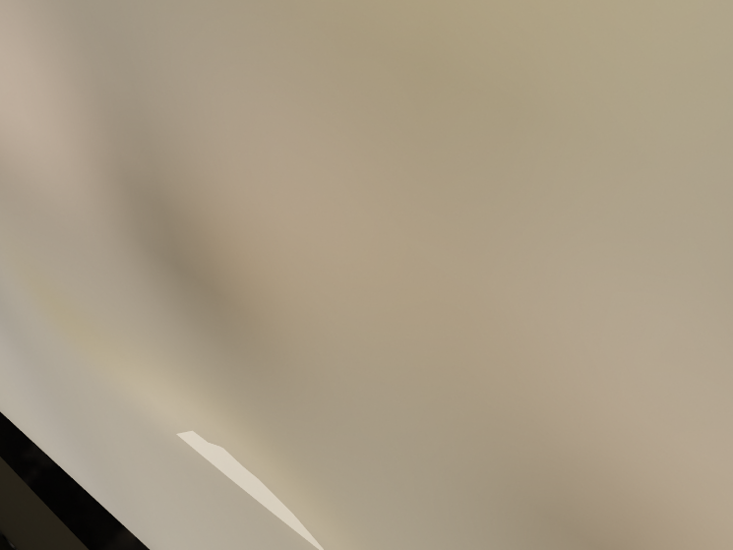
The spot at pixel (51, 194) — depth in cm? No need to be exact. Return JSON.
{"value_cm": 41}
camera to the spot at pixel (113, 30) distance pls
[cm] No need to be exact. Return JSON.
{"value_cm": 27}
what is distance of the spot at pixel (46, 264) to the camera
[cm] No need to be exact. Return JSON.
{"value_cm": 50}
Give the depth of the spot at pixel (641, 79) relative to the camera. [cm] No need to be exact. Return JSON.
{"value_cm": 16}
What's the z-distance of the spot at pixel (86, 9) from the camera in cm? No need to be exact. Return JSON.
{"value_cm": 27}
